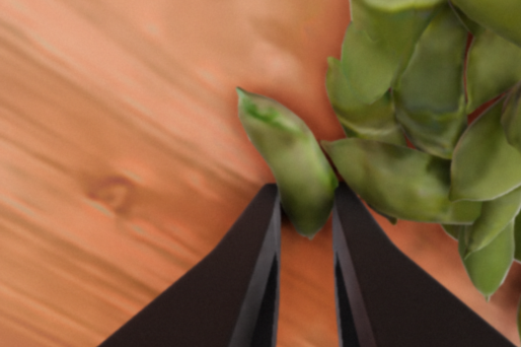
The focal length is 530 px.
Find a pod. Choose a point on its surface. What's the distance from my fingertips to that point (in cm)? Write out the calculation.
Where the fingertips would meet: pixel (306, 203), depth ≈ 11.9 cm
Pod: pixel (302, 183), depth ≈ 10.4 cm
Ahead = object depth - fingertip depth = 10.4 - 11.9 = -1.5 cm
Right of the fingertips ≈ 0.0 cm
Down from the fingertips ≈ -0.6 cm
Total distance = sqrt(ahead^2 + right^2 + down^2) = sqrt((-1.5)^2 + 0.0^2 + (-0.6)^2) = 1.6 cm
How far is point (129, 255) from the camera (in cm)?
12.3
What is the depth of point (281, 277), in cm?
12.7
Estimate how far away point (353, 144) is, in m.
0.105
